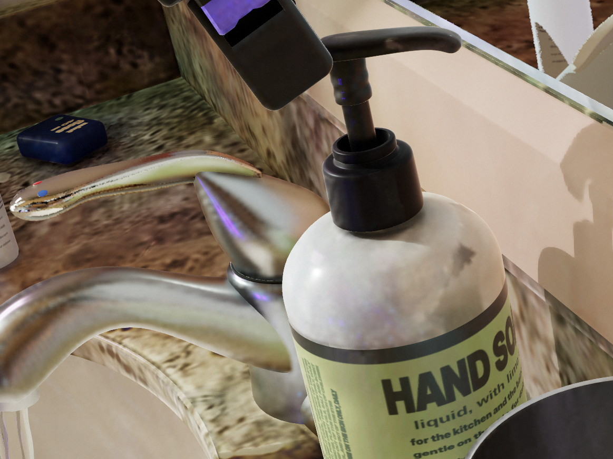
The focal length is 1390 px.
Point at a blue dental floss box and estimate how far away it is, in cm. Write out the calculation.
Pixel: (67, 138)
Opposite edges: (25, 157), (100, 121)
Span in pixels = sqrt((100 - 25)**2 + (157 - 121)**2) = 83 px
Real span ~ 5.4 cm
Distance = focal length * real span / span in pixels = 1390 * 5.4 / 83 = 90.4 cm
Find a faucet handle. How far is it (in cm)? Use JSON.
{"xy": [241, 211], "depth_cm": 52.8}
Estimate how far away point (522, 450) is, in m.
0.35
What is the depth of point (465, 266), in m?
0.40
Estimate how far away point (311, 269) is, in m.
0.41
